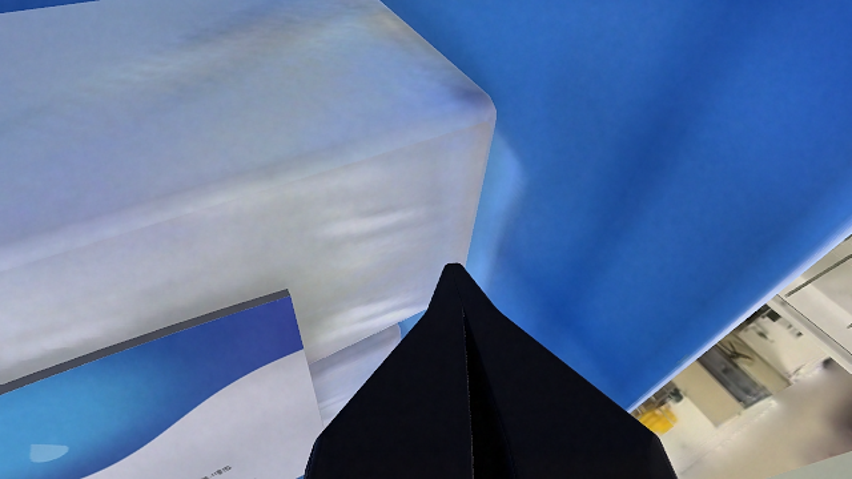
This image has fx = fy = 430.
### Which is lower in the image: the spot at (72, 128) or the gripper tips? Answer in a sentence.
The gripper tips are lower in the image.

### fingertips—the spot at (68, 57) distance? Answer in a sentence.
The Euclidean distance from the gripper fingertips to the spot at (68, 57) is 11.0 cm.

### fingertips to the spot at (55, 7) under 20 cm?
Yep.

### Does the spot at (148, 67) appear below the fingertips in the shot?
Nope.

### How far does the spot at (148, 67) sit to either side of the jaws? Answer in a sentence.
The side-to-side move that centers the gripper on the spot at (148, 67) is 7.3 cm left.

